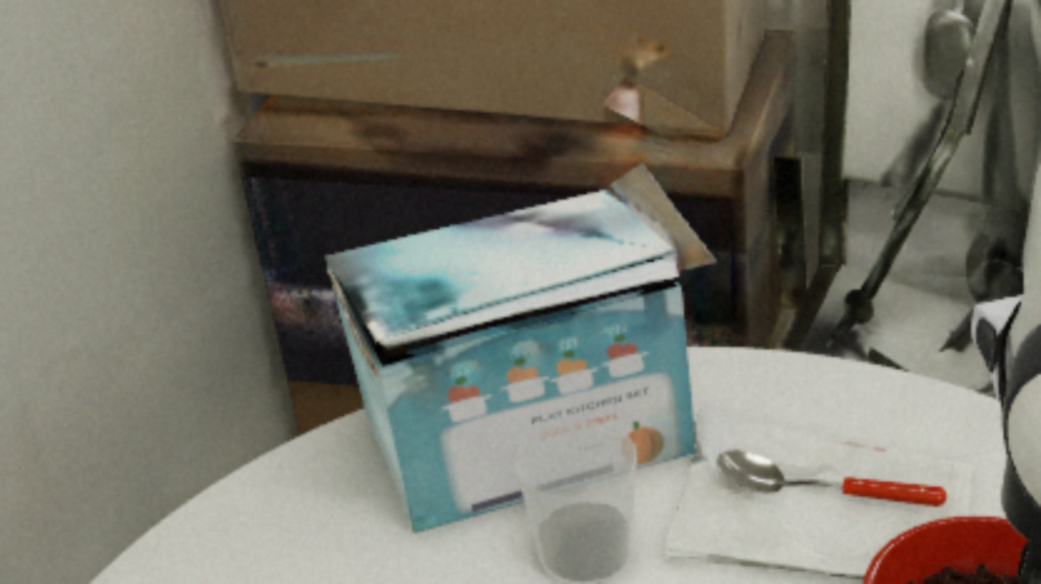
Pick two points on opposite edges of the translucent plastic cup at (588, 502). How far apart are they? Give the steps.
Physical span ≈ 7.7 cm
Opposite edges: (524, 502), (633, 502)
Apparent span = 633 − 524 = 109 px
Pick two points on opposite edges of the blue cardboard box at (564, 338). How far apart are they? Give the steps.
Physical span ≈ 26.6 cm
Opposite edges: (361, 397), (683, 304)
Apparent span = √((683 − 361)² + (397 − 304)²) = 335 px
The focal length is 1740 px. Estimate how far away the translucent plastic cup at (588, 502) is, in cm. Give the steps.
Depth = focal length × physical span / apparent span = 1740 × 7.7 / 109 = 122.9 cm
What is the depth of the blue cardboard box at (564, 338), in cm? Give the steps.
Depth = focal length × physical span / apparent span = 1740 × 26.6 / 335 = 138.2 cm
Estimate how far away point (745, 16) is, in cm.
180.0
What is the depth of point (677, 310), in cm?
128.8
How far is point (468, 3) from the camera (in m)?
1.706
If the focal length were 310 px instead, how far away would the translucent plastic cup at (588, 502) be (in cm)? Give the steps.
Depth = focal length × physical span / apparent span = 310 × 7.7 / 109 = 21.9 cm
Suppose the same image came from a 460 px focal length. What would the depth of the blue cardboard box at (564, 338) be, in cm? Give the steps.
Depth = focal length × physical span / apparent span = 460 × 26.6 / 335 = 36.5 cm
